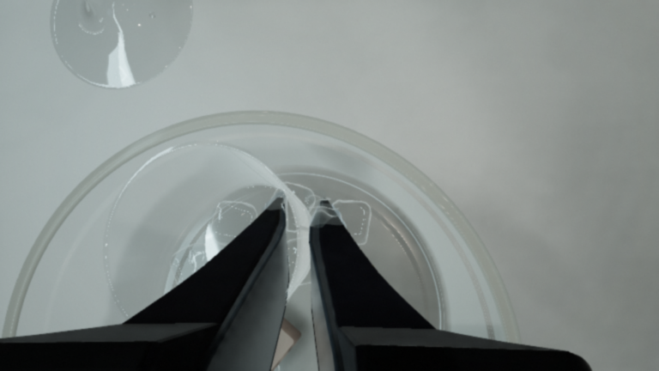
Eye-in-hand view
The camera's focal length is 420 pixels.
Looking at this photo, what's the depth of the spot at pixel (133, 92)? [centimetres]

21.2

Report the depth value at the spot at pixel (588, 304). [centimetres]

18.2

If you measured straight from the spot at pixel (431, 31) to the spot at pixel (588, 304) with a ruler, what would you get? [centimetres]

14.0

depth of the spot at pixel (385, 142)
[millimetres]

197

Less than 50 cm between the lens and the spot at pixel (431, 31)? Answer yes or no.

yes

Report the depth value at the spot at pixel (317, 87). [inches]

8.0

